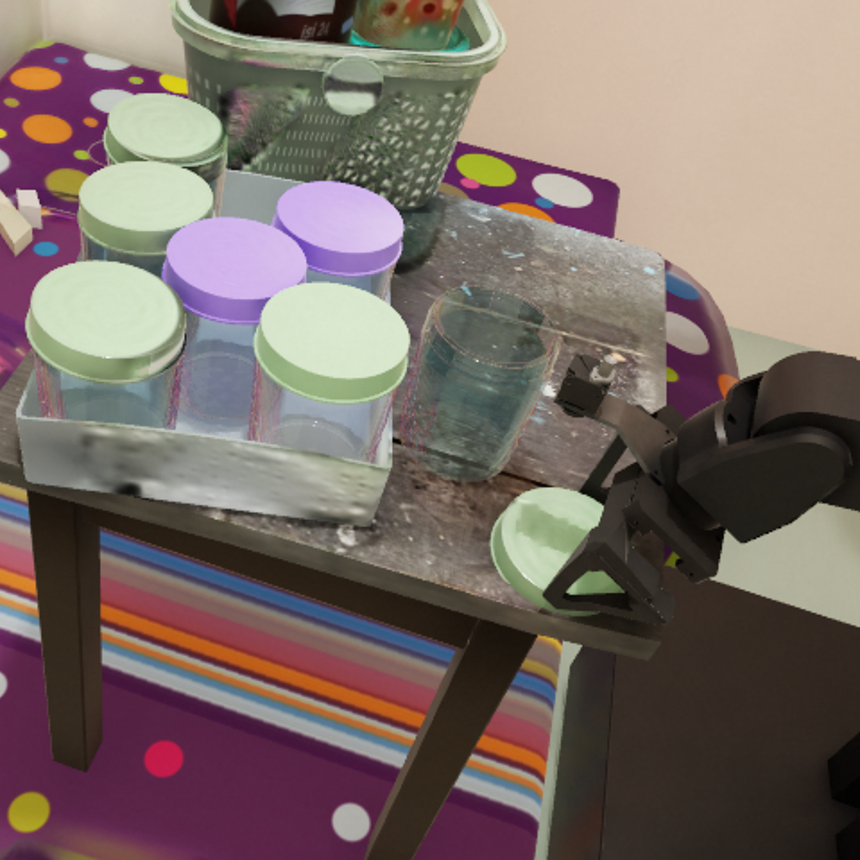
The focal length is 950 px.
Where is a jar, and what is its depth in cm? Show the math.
Pixel: (129, 405)
Edges: (38, 387), (180, 390)
Size in pixels = √((180 − 38)² + (390 − 387)²) = 142 px
Real size ≈ 8.8 cm
Distance from the camera = focal length × real size / size in pixels = 950 × 8.8 / 142 = 58.9 cm
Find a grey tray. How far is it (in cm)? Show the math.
Pixel: (208, 481)
Edges: (18, 427), (390, 468)
Size in pixels = √((390 − 18)² + (468 − 427)²) = 374 px
Real size ≈ 23.2 cm
Distance from the camera = focal length × real size / size in pixels = 950 × 23.2 / 374 = 58.9 cm
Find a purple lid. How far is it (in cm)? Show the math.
Pixel: (325, 212)
Edges: (272, 220), (401, 238)
Size in pixels = √((401 − 272)² + (238 − 220)²) = 130 px
Real size ≈ 9.3 cm
Distance from the camera = focal length × real size / size in pixels = 950 × 9.3 / 130 = 68.0 cm
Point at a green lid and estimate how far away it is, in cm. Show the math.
Pixel: (334, 352)
Edges: (254, 333), (406, 352)
Size in pixels = √((406 − 254)² + (352 − 333)²) = 153 px
Real size ≈ 9.3 cm
Distance from the camera = focal length × real size / size in pixels = 950 × 9.3 / 153 = 57.7 cm
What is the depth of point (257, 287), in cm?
60.7
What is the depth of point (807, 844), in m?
1.06
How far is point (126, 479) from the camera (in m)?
0.61
